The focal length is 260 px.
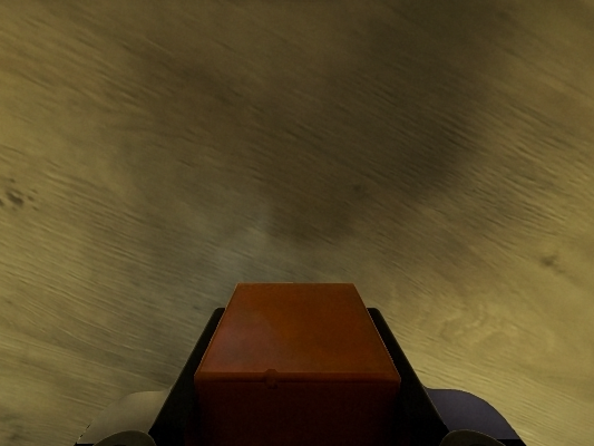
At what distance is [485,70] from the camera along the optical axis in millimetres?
130

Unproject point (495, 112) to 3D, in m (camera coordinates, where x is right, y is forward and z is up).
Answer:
(0.101, 0.135, 0.057)

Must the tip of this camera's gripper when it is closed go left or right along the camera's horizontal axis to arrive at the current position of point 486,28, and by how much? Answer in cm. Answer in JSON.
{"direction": "right", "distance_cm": 9.1}

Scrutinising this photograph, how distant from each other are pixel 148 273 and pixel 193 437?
12.1cm

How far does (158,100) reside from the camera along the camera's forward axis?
0.125 m

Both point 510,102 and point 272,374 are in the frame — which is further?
point 510,102

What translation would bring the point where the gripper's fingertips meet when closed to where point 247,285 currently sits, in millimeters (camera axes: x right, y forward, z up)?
(-15, 0, 15)

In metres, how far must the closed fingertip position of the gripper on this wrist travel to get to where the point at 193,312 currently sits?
0.097

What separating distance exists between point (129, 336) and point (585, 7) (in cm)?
29.5

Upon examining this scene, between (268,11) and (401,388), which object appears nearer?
(401,388)

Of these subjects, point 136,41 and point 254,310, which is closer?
point 254,310

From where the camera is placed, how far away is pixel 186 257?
5.73 inches

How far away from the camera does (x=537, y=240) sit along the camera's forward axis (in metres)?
0.154

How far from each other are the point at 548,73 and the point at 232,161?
0.165 m

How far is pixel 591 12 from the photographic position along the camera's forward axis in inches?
4.98

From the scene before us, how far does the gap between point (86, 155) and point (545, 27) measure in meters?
0.234

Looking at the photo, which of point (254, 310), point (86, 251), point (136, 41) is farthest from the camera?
point (86, 251)

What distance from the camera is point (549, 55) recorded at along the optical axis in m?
0.130

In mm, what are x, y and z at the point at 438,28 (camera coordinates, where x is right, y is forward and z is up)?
(67, 124, 92)

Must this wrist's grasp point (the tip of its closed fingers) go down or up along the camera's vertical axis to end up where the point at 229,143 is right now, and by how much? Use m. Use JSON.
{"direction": "up", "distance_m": 0.076}

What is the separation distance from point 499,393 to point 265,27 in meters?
0.265

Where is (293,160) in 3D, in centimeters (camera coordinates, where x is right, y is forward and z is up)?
(-0.2, 13.6, 3.3)

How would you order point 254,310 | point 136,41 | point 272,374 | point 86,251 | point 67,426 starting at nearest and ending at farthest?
point 272,374 → point 254,310 → point 136,41 → point 86,251 → point 67,426

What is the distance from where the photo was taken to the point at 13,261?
0.463ft

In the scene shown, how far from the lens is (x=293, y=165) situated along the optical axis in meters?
0.136

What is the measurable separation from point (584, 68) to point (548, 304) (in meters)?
0.133

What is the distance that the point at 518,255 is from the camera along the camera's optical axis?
0.511 ft
